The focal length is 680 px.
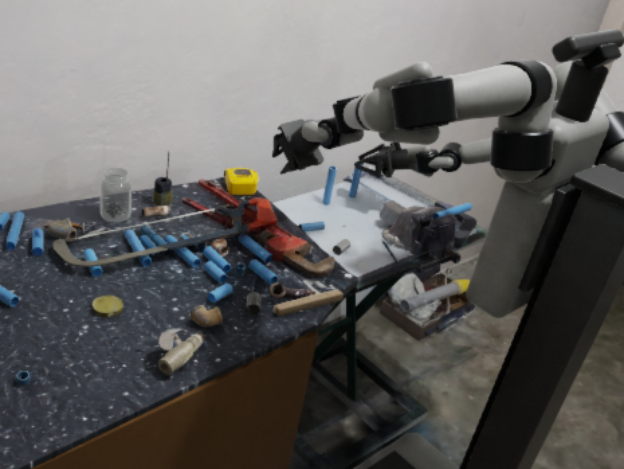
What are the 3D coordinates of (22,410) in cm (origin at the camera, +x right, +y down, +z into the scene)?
(-42.6, 25.9, 97.1)

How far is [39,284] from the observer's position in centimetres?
122.5

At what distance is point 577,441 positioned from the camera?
2.46 meters

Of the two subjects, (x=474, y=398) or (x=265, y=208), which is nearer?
(x=265, y=208)

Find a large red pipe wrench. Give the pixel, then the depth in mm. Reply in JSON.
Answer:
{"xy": [294, 253], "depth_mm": 1426}

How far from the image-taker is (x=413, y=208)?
1.83 m

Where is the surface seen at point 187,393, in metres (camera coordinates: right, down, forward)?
(-0.200, 0.254, 1.082)

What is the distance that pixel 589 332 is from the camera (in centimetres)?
136.0

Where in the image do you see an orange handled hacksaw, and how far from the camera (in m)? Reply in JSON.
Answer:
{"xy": [65, 254], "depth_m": 1.281}

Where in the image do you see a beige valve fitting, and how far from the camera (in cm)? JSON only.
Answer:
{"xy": [172, 359], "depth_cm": 107.9}

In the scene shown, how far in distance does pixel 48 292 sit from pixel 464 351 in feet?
6.32

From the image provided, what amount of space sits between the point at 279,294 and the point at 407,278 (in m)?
1.66

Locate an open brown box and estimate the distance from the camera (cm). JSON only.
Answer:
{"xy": [399, 320], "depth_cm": 281.7}

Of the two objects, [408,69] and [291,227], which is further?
[291,227]

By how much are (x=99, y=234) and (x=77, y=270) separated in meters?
0.14

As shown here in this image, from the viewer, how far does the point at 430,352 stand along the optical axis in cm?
272.4

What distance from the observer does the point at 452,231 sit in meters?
1.78

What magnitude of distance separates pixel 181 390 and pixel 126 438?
0.362 ft

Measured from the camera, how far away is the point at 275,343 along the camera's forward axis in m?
1.20

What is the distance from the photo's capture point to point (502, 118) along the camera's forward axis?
1.18 metres

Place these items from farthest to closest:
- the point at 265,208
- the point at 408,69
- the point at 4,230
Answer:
the point at 265,208
the point at 4,230
the point at 408,69
